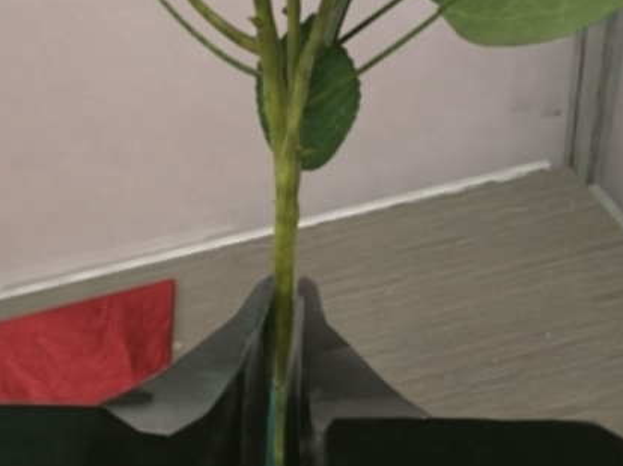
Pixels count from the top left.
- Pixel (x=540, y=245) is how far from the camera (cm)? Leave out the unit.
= 49.9
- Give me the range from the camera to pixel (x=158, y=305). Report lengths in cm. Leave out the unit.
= 52.9
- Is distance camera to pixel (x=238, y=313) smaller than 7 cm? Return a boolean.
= false
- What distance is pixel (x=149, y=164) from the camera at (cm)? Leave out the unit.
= 54.2
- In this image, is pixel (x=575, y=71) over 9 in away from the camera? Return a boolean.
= true
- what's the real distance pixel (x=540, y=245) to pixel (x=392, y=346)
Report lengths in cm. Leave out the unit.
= 16.0
